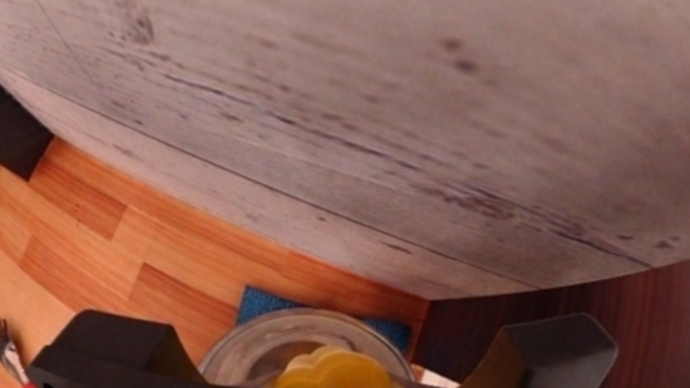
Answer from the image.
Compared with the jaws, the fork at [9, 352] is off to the left.
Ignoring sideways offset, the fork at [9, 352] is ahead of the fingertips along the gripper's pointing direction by 0.6 centimeters.
